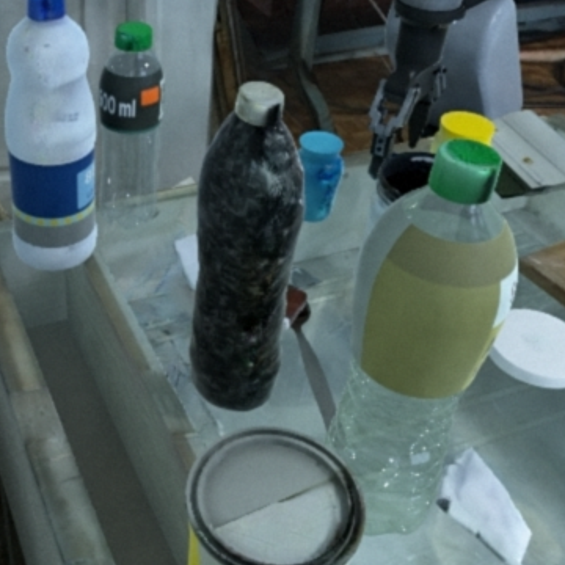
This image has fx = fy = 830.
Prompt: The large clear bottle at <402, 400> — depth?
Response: Its depth is about 51 centimeters.

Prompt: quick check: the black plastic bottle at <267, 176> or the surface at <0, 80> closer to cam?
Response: That would be the black plastic bottle at <267, 176>.

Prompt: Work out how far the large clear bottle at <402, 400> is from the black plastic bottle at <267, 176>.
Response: I get 16 centimeters.

